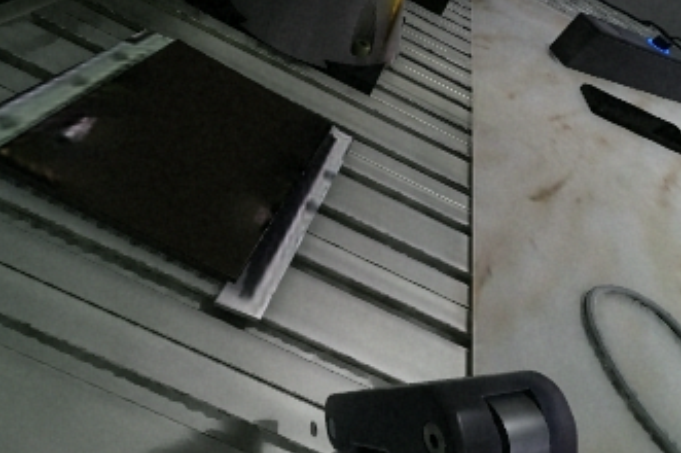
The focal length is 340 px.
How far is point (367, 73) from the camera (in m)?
0.323
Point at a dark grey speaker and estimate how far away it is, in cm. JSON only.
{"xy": [620, 60], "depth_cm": 53.3}
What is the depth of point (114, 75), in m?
0.223
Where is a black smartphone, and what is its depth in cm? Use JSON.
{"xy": [636, 122], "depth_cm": 46.8}
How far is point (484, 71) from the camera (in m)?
0.430
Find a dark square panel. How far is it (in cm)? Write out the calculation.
Position in the image: (274, 161)
Edges: (37, 84), (305, 232)
Size in the image = sqrt((305 - 37)**2 + (232 - 84)**2) = 306 px
Actual size ~ 18.1 cm
Depth = focal length * actual size / size in the image = 340 * 18.1 / 306 = 20.1 cm
